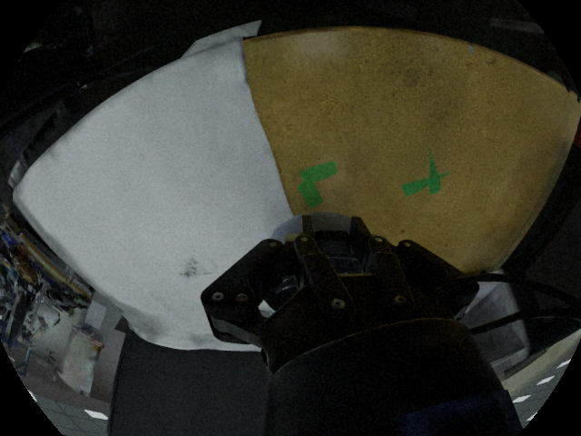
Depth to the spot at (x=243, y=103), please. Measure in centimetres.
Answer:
approx. 19.5 centimetres
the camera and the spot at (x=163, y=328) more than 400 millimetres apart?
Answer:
yes
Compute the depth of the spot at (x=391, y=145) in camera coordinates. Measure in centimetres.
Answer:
approx. 22.0 centimetres
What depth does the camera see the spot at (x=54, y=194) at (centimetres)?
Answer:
approx. 28.3 centimetres
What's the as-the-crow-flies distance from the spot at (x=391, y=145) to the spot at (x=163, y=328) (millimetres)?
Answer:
approx. 1057 millimetres
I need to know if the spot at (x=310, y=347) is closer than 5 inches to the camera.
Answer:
yes
